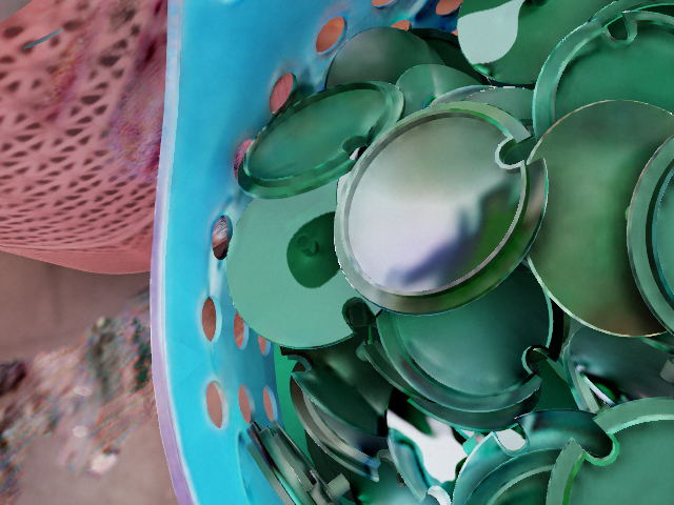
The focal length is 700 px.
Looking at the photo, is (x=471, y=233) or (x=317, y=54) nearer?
(x=471, y=233)

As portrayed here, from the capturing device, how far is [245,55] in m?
0.28

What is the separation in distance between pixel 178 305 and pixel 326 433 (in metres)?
0.08

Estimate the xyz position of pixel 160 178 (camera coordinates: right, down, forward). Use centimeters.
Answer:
(-6.6, -2.8, 26.3)

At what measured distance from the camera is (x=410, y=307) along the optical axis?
0.22 meters

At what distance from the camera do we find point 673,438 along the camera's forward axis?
0.744 feet

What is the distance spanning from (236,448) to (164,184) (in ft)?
0.37

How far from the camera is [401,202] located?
24.2 cm

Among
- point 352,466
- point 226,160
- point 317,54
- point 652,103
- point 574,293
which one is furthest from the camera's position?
point 317,54

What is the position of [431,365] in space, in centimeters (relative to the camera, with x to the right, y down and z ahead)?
(3.6, 4.4, 27.1)

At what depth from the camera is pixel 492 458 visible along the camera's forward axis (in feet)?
0.82

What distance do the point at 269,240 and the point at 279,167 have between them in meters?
0.03

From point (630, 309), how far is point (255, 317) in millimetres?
134

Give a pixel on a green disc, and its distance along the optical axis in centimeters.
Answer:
[319,142], 28.9 centimeters

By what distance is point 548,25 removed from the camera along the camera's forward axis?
0.29 meters

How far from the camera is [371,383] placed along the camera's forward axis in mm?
289

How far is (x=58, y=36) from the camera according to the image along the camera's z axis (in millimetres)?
251

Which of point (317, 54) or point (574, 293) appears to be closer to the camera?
point (574, 293)
